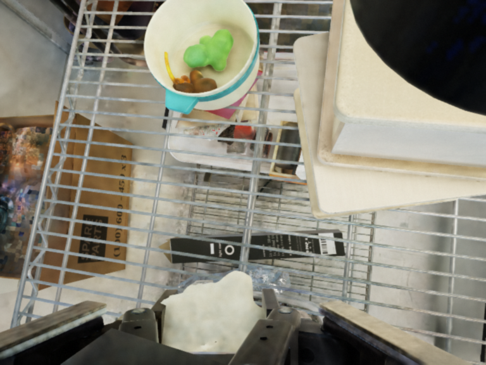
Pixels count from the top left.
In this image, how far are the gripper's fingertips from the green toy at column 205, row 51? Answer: Roughly 30.1cm
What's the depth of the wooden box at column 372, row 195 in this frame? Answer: Roughly 25.2cm
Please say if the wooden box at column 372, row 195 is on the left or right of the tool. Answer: Right
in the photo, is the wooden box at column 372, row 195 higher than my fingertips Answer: Yes
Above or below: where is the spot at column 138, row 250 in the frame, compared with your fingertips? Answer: Above
